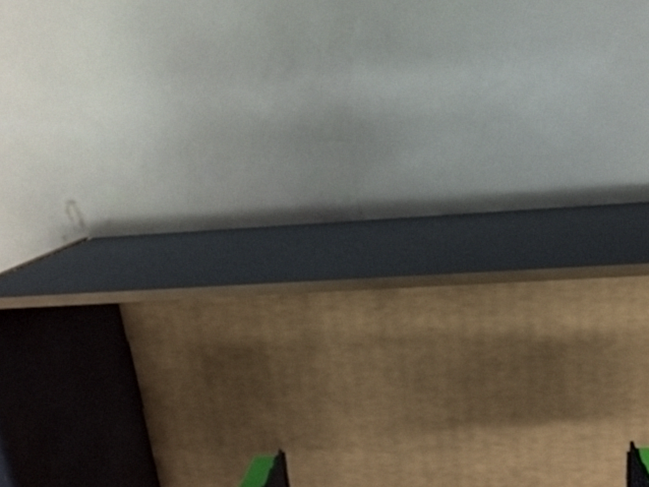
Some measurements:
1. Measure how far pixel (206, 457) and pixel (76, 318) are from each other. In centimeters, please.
6.9 centimeters
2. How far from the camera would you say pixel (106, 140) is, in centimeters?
17.3 centimeters
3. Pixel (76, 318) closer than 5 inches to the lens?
no
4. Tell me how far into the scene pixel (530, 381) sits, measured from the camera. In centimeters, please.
16.4 centimeters
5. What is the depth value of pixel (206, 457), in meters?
0.197 meters
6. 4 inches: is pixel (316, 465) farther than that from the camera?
yes
